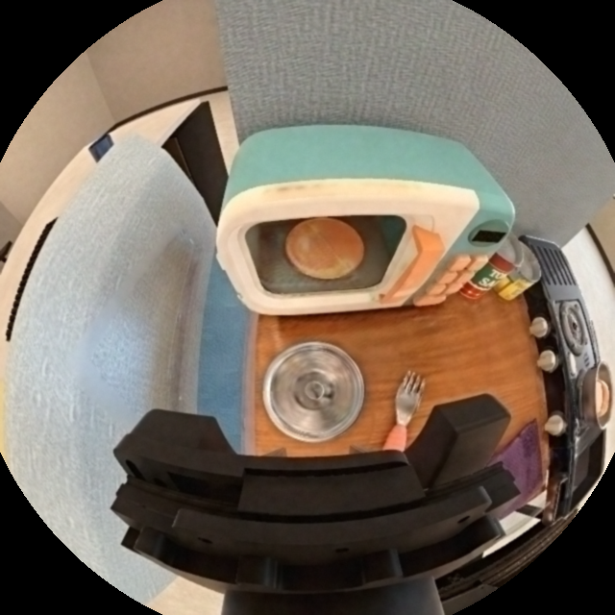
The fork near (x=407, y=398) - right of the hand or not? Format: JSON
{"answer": true}

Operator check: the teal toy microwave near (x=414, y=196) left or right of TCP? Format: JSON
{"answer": "right"}

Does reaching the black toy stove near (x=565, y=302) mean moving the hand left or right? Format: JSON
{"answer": "right"}

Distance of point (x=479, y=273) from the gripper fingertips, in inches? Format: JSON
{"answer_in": 9.3}

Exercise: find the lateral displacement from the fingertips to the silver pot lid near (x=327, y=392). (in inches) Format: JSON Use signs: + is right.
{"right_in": 0.4}

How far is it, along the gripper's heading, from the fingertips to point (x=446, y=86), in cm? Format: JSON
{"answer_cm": 5.1}

